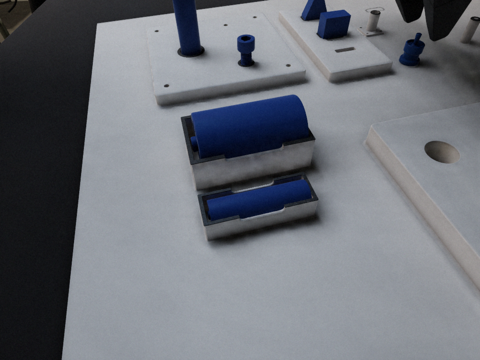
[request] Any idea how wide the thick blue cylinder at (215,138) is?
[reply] About 27 millimeters.
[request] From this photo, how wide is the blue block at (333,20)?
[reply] About 24 millimeters.
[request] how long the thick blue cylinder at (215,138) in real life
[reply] About 61 millimeters.
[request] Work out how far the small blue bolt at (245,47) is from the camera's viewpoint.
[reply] About 225 millimeters.
